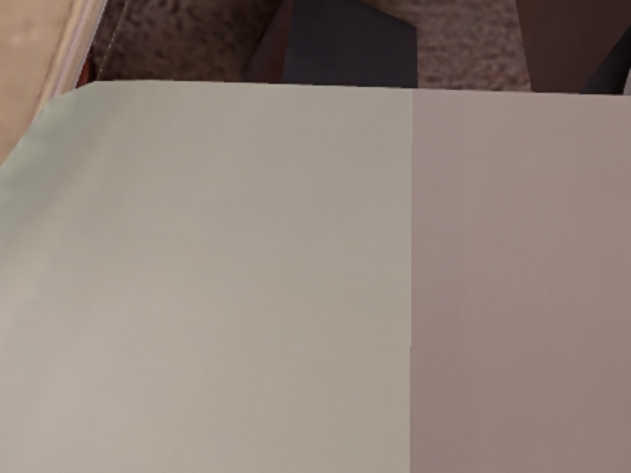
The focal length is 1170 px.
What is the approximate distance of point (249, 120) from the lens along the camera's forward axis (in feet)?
0.27

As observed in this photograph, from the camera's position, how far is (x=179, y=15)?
1.25 meters

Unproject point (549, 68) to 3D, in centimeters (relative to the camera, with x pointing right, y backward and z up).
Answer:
(9.1, -45.3, 6.6)

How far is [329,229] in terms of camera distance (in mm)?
71

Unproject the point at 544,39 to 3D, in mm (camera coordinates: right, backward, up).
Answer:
(93, -470, 80)

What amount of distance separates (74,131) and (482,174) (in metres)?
0.03

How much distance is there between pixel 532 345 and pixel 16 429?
0.03 meters

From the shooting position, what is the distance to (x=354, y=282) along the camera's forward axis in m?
0.07

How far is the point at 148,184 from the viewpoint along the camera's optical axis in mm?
75

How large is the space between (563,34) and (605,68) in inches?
1.85

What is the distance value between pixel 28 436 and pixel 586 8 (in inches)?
16.32

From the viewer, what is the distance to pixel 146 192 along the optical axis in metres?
0.07

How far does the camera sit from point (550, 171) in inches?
3.01

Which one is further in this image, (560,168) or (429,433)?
(560,168)

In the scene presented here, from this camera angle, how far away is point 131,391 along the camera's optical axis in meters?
0.06

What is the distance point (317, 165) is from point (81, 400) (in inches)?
1.00

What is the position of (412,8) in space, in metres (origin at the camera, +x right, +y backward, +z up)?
(0.102, -1.229, 0.241)

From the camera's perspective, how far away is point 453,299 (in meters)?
0.07
